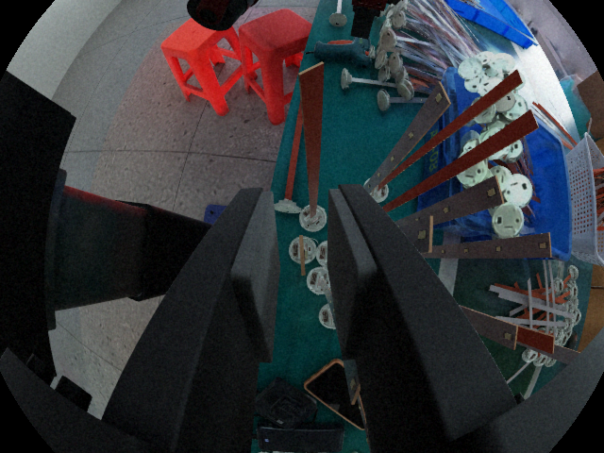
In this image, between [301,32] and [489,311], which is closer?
[489,311]

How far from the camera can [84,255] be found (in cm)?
18.9

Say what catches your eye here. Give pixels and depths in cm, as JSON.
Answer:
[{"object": "red plastic stool", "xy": [271, 31], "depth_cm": 70.7}]

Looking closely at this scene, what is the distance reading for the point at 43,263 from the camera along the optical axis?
0.393ft

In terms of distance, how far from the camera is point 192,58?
29.53 inches

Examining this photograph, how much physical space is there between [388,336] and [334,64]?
501 millimetres

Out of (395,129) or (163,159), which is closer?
(395,129)

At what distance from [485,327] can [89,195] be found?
369mm

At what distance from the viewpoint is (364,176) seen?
358mm

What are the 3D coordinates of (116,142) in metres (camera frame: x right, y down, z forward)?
(-1.325, -0.597, 1.199)

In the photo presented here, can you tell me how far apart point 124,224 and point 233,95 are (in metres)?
1.222

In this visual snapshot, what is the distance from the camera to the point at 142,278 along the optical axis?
1.018 ft

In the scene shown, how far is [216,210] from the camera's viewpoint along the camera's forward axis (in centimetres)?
109.4

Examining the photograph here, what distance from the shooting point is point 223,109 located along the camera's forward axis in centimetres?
113.3

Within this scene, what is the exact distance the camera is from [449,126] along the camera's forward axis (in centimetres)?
14.3

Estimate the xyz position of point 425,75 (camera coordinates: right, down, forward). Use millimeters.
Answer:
(242, -296, 342)

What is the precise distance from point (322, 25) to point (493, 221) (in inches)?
21.53

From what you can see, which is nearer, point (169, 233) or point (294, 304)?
point (294, 304)
